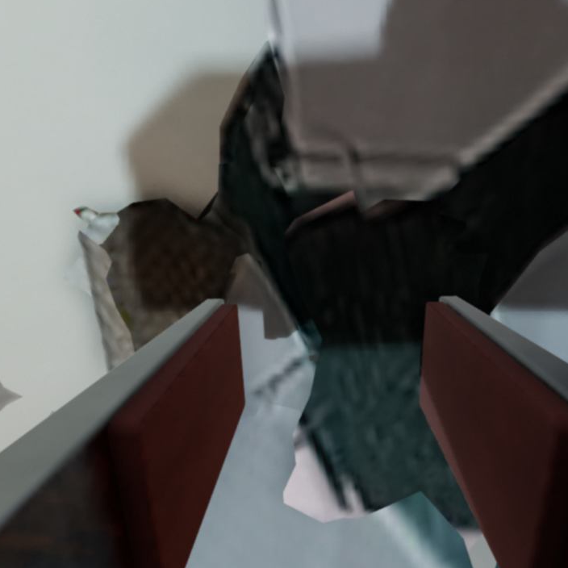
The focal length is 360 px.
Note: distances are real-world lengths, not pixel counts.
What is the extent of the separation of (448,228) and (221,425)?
0.07 meters

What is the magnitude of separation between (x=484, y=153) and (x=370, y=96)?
1.03 inches

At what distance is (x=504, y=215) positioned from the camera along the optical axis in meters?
0.08

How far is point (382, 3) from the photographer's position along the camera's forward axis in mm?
71

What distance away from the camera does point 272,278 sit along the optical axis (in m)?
0.10

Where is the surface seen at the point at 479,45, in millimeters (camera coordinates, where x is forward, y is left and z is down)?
(65, -37, -43)

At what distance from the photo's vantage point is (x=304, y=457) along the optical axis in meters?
0.08

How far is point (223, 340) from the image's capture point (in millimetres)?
62

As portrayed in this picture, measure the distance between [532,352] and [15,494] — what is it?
2.05 inches

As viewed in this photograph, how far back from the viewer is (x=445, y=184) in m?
0.07

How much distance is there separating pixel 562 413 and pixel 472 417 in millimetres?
18

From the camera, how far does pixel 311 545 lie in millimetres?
81

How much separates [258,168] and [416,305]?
0.178 ft

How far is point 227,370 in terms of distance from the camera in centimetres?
6.5

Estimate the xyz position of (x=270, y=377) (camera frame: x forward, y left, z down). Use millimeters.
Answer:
(104, 2, 28)

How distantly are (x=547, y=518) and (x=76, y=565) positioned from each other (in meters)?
0.04

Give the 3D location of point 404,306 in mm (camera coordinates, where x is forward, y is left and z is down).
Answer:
(82, -30, 6)

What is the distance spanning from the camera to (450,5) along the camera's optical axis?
0.07m
